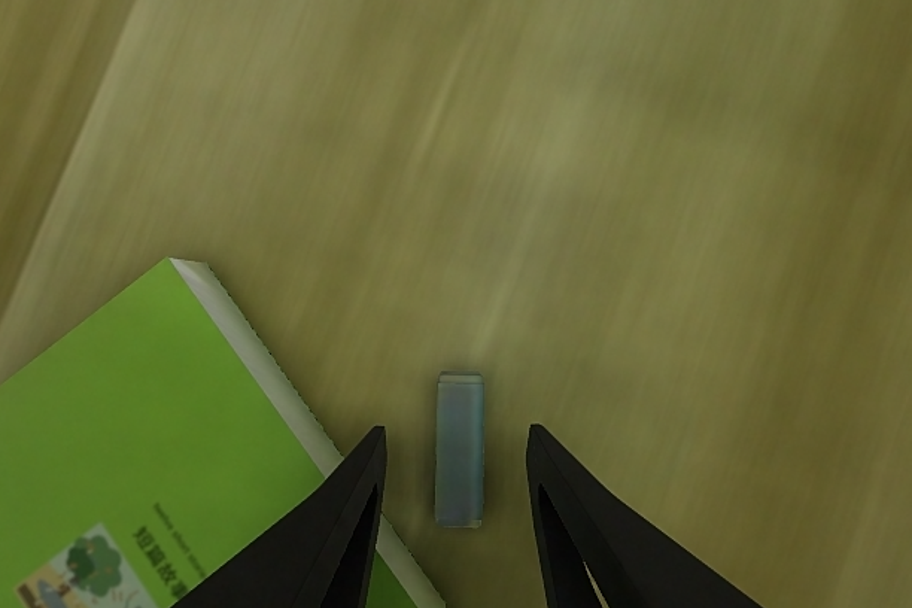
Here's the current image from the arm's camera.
the depth at the eraser near (465, 462)?
A: 18 cm
B: 26 cm
C: 13 cm
D: 9 cm

C

How big is the eraser near (465, 462) along its longest side?
A: 8 cm
B: 11 cm
C: 5 cm

C

